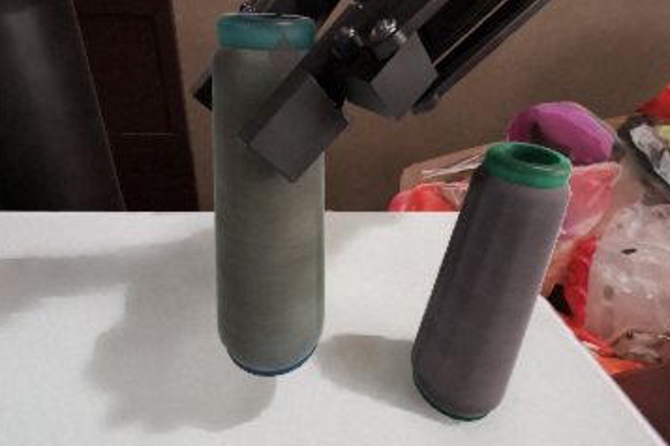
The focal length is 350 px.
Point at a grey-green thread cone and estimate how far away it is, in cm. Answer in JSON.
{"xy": [276, 328], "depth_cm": 10.4}
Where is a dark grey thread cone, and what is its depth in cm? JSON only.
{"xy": [532, 178], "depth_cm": 9.6}
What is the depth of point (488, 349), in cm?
11.9
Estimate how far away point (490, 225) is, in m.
0.105
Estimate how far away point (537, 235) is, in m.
0.101
